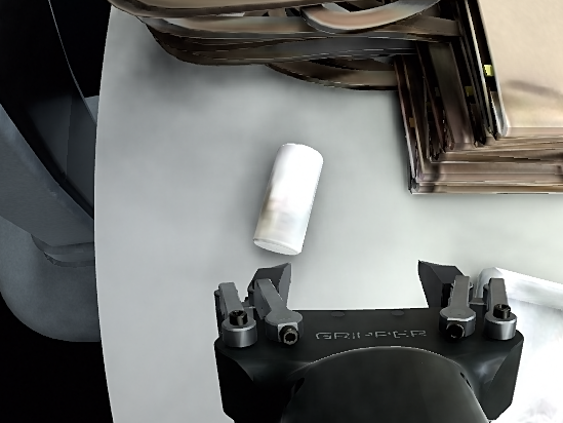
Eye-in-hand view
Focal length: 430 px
From the viewpoint of this shot, is point (x=400, y=386) under 5 cm away? Answer in JSON. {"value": false}
From the viewpoint of this shot, is the white cylinder at pixel (x=294, y=176) under 21 cm away? Answer in JSON. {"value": false}
From the viewpoint of this shot, is the tote at pixel (x=535, y=51) under 43 cm away? Answer in JSON. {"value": true}
From the viewpoint of this shot, is point (x=455, y=391) under 15 cm away? Answer in JSON. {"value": true}
From the viewpoint of this shot, is point (x=99, y=215) under 59 cm away? Answer in JSON. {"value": true}
From the viewpoint of this shot, is point (x=181, y=267) under 10 cm away? Answer in JSON. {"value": false}
How much distance separates the camera from point (x=393, y=93) in centimetres? Answer in JSON. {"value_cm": 36.3}
